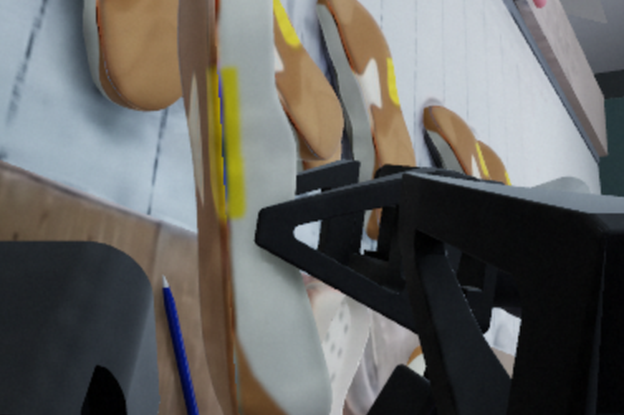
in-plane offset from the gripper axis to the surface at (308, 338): Right 3 cm, then down 12 cm.
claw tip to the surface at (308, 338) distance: 17 cm.
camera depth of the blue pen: 50 cm.
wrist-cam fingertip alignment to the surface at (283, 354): Right 2 cm, then down 12 cm.
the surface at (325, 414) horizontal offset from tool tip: Right 4 cm.
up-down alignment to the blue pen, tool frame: Down 28 cm.
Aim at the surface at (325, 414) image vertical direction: Down.
